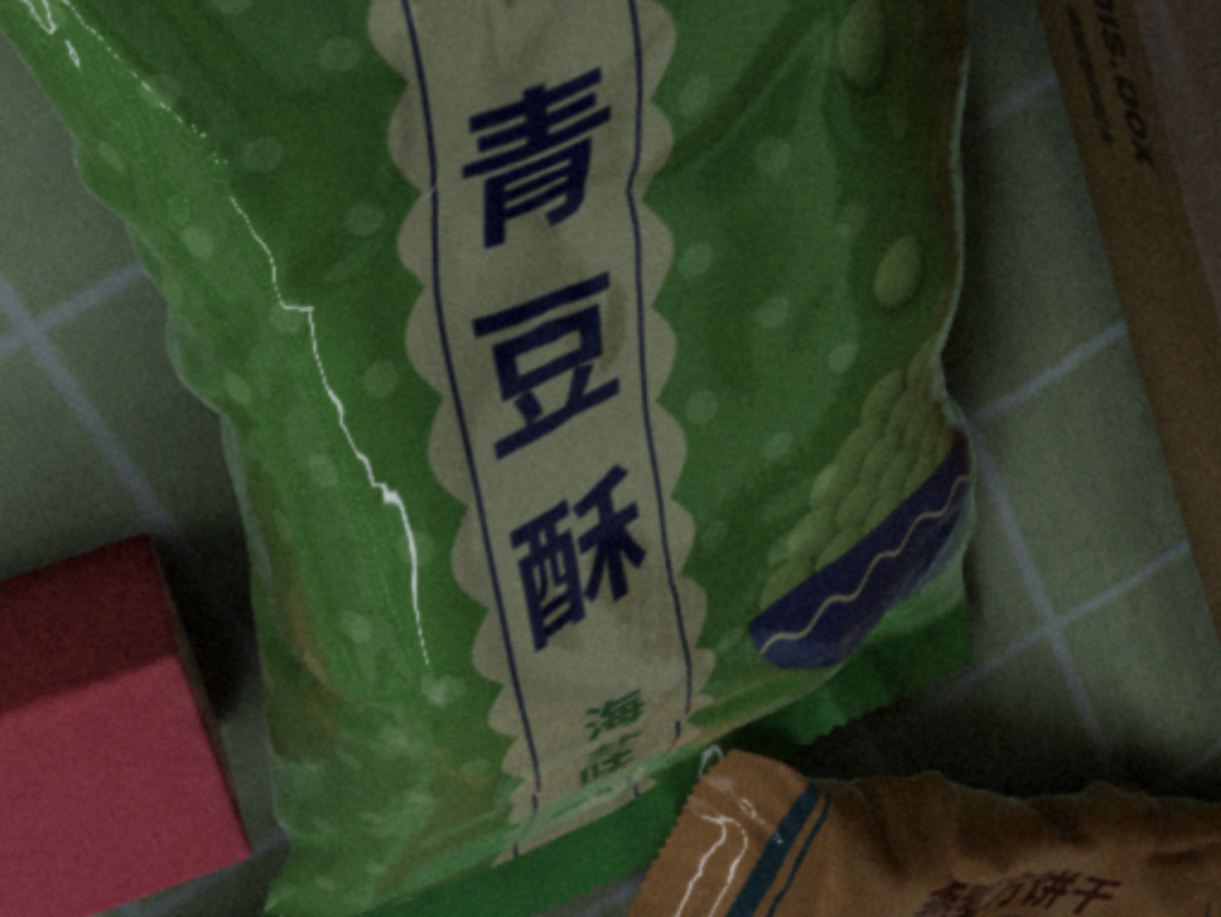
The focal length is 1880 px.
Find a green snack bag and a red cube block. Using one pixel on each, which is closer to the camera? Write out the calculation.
Green snack bag: at (422, 195), depth ≈ 19.5 cm
Red cube block: at (94, 714), depth ≈ 24.7 cm
Comparison: 19.5 < 24.7
Closer: green snack bag
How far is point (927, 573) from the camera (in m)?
0.275
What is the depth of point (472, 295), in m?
0.199
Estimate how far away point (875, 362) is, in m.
0.229
